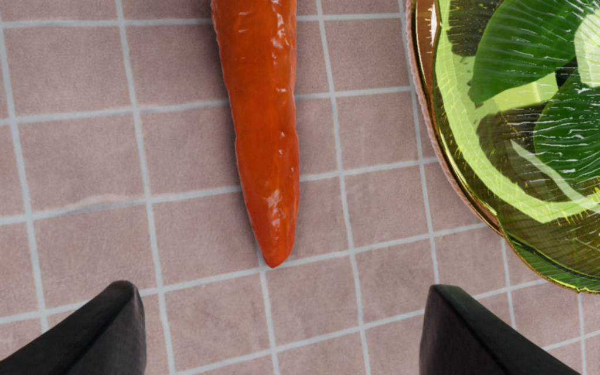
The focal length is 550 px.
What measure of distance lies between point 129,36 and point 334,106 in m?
0.100

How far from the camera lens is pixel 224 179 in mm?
250

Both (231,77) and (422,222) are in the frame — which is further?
(422,222)

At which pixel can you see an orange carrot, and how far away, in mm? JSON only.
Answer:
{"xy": [271, 193], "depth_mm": 237}

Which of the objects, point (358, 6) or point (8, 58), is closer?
point (8, 58)

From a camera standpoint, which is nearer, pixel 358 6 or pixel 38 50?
pixel 38 50

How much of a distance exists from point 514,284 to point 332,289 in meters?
0.115

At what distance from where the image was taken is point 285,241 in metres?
0.248

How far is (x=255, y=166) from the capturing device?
23.6 centimetres

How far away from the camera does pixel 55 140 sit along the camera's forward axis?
0.729ft

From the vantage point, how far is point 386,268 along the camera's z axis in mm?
281

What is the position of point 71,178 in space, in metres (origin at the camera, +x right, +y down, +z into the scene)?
(-0.095, -0.004, 0.227)

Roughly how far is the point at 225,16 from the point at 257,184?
72mm

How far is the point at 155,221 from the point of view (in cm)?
23.8

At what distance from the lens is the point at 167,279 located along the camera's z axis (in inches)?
9.49

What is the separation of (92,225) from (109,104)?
0.052 metres

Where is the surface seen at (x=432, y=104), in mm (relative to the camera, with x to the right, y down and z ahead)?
(60, -38, 246)

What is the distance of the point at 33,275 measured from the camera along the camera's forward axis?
22.3 cm
